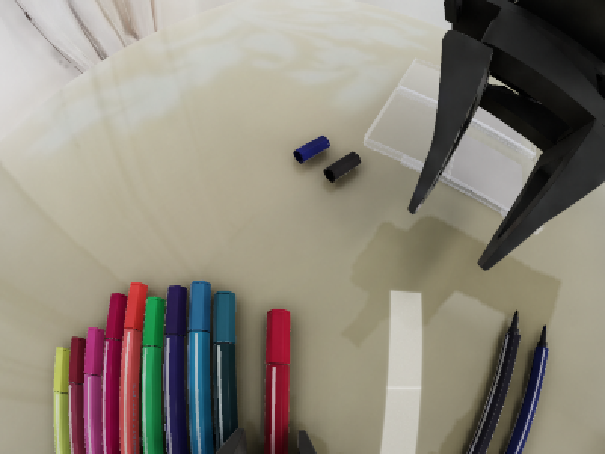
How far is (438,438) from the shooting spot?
0.106 m

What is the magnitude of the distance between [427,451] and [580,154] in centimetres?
14.8

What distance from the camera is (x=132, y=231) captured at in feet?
0.544

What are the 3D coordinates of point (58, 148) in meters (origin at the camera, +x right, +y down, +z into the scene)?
(-0.257, -0.087, 0.217)

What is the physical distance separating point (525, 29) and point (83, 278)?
0.263 m

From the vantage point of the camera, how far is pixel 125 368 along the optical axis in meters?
0.111

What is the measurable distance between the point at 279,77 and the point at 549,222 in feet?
0.960

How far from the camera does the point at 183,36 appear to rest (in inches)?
14.09

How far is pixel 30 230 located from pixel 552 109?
0.344 metres

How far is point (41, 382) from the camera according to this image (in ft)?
0.345

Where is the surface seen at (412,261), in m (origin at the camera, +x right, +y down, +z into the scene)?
(0.066, 0.020, 0.161)

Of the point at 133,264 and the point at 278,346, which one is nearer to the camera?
the point at 278,346

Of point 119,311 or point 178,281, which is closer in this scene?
point 119,311

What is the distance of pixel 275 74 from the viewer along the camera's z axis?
0.895ft

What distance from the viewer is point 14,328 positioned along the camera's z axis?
120 mm

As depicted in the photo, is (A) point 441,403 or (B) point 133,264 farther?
(B) point 133,264

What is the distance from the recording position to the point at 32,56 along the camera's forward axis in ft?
1.794
